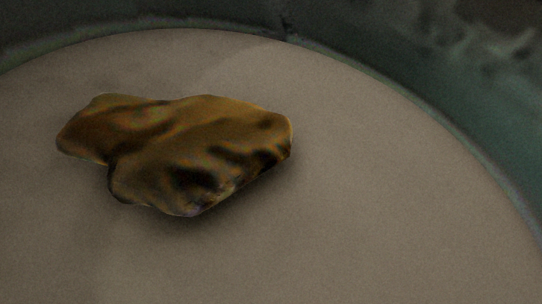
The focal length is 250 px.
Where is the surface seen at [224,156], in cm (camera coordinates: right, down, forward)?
(-1.2, 0.1, 6.9)

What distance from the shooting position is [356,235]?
83 mm

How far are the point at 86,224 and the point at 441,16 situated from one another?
21.6 centimetres

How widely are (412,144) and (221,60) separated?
0.12 metres

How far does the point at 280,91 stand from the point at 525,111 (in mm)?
138

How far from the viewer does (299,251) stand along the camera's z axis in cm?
7.5

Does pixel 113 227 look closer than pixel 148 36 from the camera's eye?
Yes

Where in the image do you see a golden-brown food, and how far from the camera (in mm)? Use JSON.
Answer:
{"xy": [207, 134], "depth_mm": 72}

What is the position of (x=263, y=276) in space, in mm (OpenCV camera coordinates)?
(-1, 33, 68)

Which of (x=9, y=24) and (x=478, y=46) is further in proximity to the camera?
(x=478, y=46)

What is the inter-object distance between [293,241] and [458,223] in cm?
7.4

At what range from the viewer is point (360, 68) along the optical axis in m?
0.19

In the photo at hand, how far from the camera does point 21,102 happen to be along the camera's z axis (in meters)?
0.09

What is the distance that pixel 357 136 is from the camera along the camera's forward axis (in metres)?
0.12

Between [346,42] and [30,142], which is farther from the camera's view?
[346,42]

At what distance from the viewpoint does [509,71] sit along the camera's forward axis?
13.0 centimetres

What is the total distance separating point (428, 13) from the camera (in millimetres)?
158

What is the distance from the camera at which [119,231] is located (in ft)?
0.23
